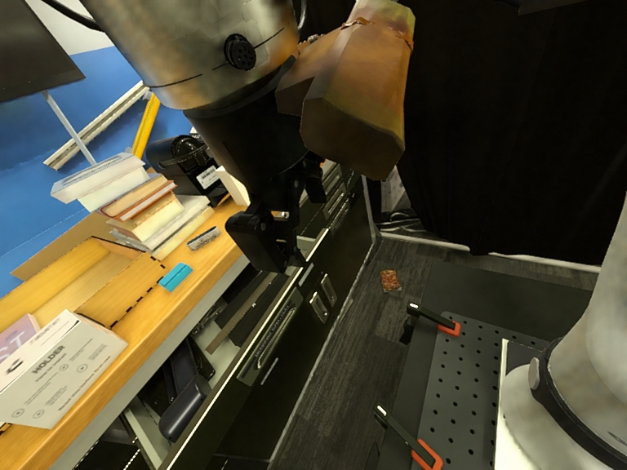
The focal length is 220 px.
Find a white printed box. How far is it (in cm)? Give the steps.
Pixel: (67, 341)
Edges: (22, 344), (80, 397)
Size in the image = sqrt((80 - 22)**2 + (397 - 344)**2) = 79 px
Actual size ~ 12.4 cm
Distance from the camera = focal length * actual size / size in the image = 220 * 12.4 / 79 = 34.5 cm
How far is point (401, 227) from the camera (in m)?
1.680
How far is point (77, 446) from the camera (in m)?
0.352
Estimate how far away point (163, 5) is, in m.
0.075
